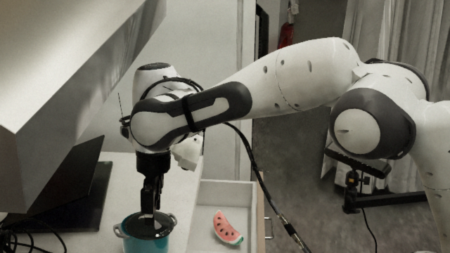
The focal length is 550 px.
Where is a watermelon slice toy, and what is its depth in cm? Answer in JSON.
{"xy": [223, 231], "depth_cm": 161.0}
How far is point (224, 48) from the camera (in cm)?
171.0
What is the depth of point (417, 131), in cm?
77.4
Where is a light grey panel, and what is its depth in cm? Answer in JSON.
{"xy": [243, 8], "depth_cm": 165.9}
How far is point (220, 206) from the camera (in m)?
1.807
